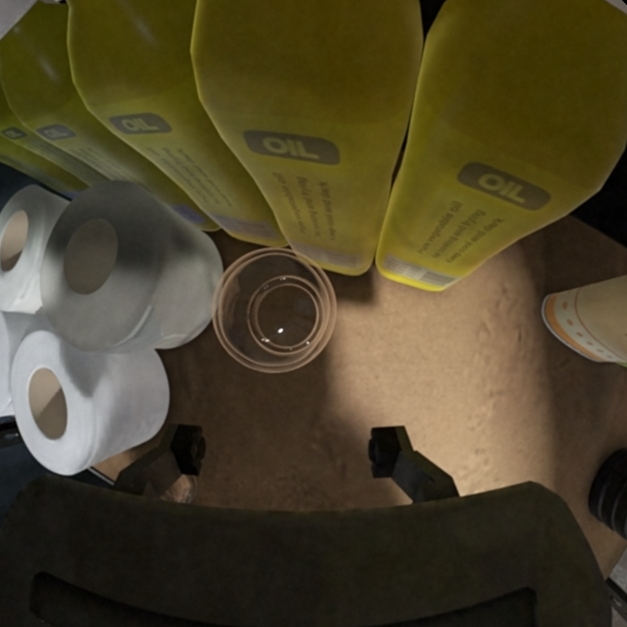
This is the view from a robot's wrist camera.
Operator: Estimate the distance from the camera to the clear cup at (282, 327).
Robot: about 15.1 cm
Operator: Estimate the distance from the camera to the tan powder container at (581, 318).
Robot: about 16.5 cm
Operator: Estimate the distance from the camera to the toilet roll at (55, 387).
Robot: about 18.4 cm
Operator: Estimate the distance from the camera to the point at (577, 341).
Robot: about 19.0 cm
Operator: Estimate the distance from the camera to the oil bottle at (305, 67).
Robot: about 5.0 cm
Operator: Estimate the distance from the camera to the point at (191, 583).
Robot: about 5.6 cm
Operator: Do you think the point at (22, 345) or the point at (178, 117) is closer to the camera?
Robot: the point at (178, 117)
